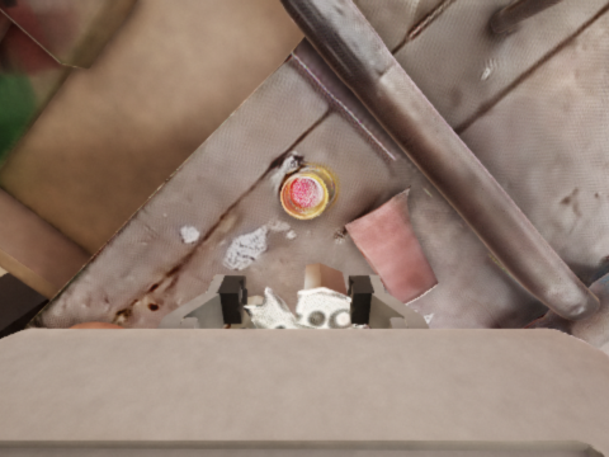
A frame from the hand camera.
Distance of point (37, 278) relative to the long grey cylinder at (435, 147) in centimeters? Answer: ~36 cm
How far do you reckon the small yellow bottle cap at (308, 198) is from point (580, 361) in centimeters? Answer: ~17 cm
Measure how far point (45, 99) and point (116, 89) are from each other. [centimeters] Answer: ~7 cm
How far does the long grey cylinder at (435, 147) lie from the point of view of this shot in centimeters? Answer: ~19 cm
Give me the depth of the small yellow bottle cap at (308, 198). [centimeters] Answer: ~22 cm
